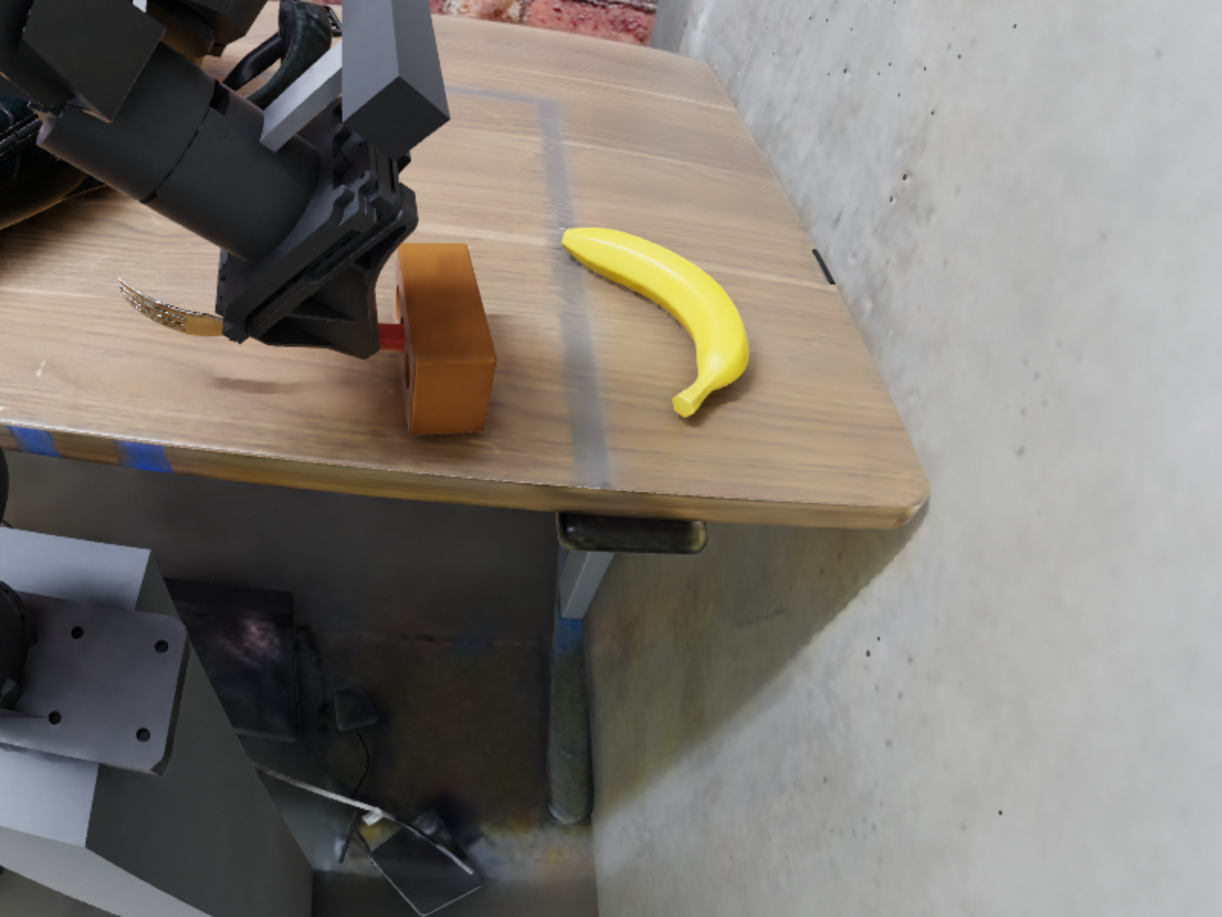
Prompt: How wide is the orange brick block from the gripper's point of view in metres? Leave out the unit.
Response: 0.043

